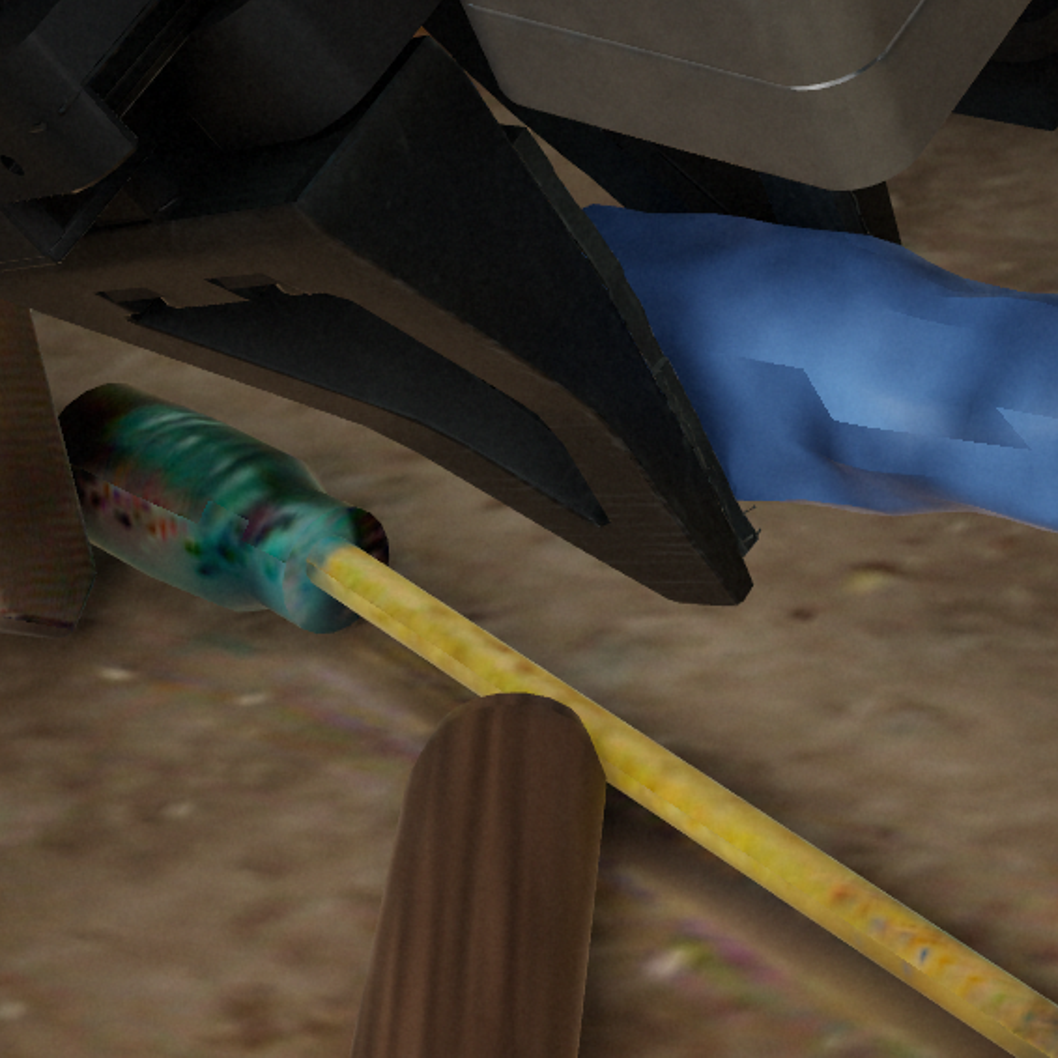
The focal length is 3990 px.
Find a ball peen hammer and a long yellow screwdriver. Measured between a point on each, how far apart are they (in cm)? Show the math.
Ball peen hammer: pixel (490, 946), depth ≈ 70.2 cm
Long yellow screwdriver: pixel (247, 550), depth ≈ 84.5 cm
Gap in the image plane ≈ 8.9 cm
Depth gap = 84.5 - 70.2 = 14.3 cm
Straight-line distance = √(gap in the image plane² + depth gap²) = √(8.9² + 14.3²) = 16.8 cm
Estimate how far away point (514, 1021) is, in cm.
68.7
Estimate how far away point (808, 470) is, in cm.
38.6
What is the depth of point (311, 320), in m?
0.393
